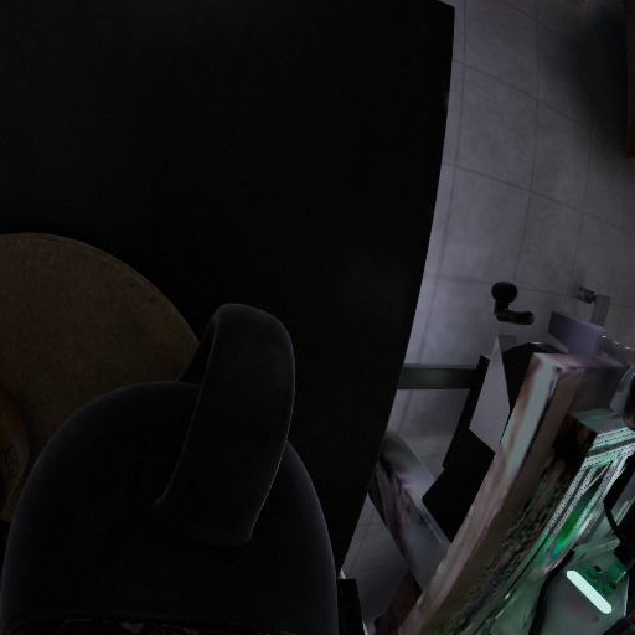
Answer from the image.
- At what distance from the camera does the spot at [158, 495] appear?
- 7.2 centimeters
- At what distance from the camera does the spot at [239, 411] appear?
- 6.6 centimeters
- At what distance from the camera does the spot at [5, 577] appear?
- 5.6 centimeters
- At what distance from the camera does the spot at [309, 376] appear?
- 19.6 centimeters
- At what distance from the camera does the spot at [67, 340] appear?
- 14.6 centimeters
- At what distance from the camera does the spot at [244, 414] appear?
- 6.6 centimeters
